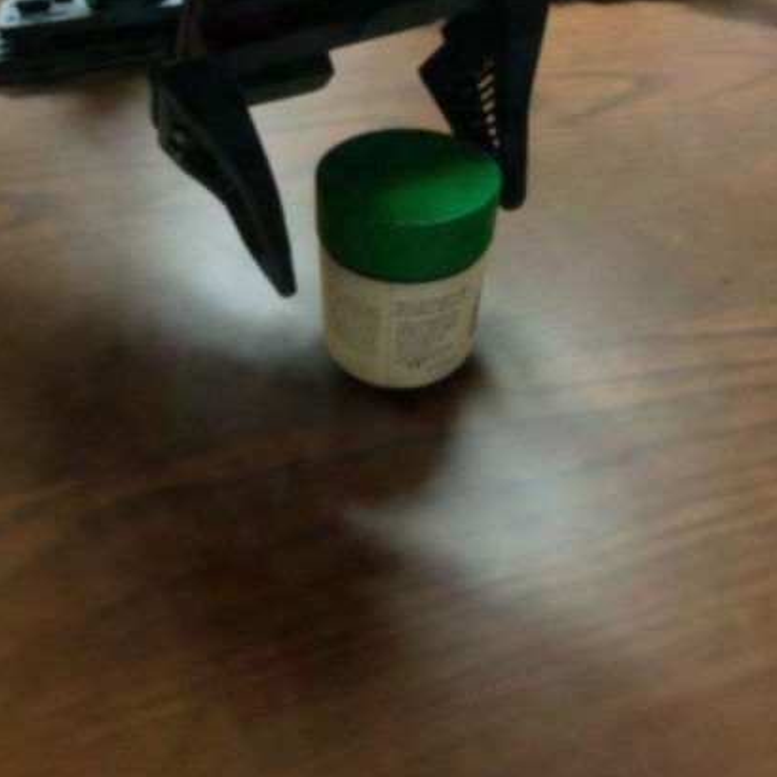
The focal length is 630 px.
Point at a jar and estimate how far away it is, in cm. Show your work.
Position in the image: (424, 342)
Edge pixels: (323, 313), (476, 320)
Apparent size = √((476 − 323)² + (320 − 313)²) = 153 px
Physical size ≈ 6.1 cm
Depth = focal length × physical size / apparent size = 630 × 6.1 / 153 = 25.1 cm
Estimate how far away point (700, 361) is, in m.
0.267
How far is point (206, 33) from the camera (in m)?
0.202
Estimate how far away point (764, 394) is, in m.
0.253
